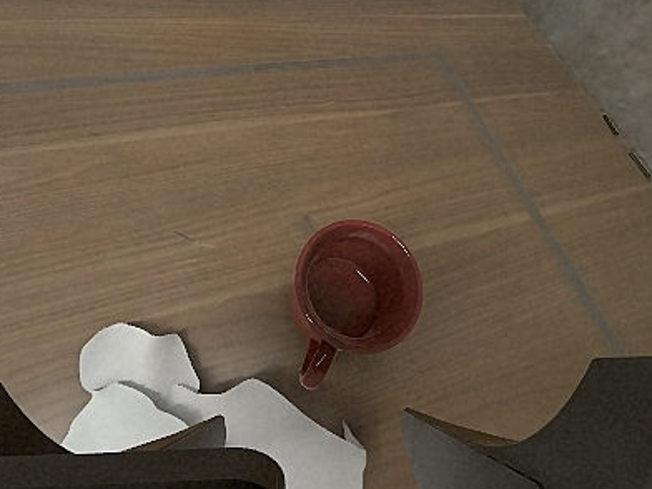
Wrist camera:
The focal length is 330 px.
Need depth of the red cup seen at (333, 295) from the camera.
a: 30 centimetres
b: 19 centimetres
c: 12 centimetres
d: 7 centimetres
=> a
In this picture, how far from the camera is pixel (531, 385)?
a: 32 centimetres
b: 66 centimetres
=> a
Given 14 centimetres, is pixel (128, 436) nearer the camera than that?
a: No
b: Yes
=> a
